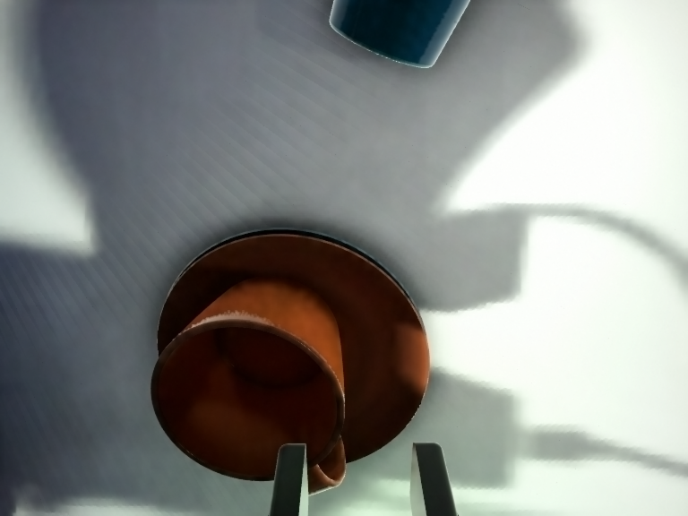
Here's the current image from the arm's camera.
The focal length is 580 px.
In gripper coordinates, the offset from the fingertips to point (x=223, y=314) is 38 mm to the left, 25 mm up and 34 mm forward.
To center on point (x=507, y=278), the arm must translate right.
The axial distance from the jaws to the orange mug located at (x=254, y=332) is 70 mm.
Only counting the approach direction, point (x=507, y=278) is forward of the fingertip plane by 71 mm.
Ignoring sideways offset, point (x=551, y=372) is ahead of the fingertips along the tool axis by 70 mm.
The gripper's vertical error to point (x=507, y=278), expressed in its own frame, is 20 mm up.
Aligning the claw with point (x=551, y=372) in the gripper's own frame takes 72 mm to the right and 17 mm down.
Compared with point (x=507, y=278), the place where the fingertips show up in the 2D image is lower.
